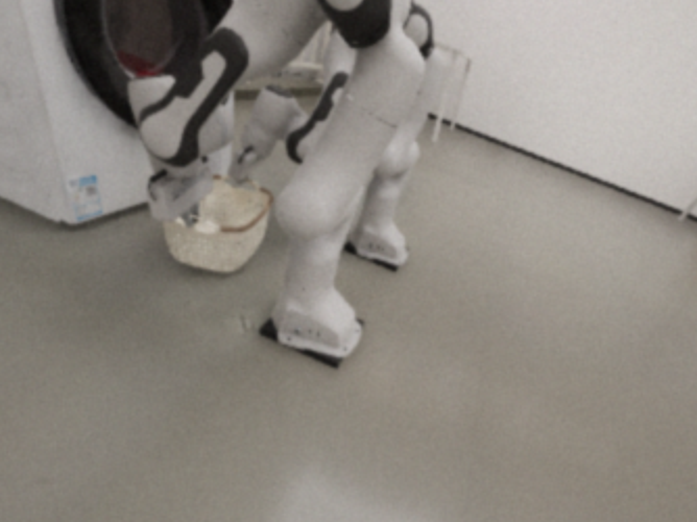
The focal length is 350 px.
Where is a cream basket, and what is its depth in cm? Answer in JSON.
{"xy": [218, 234], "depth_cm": 84.6}
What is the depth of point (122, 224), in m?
0.990
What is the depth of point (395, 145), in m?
1.002
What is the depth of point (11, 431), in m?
0.528
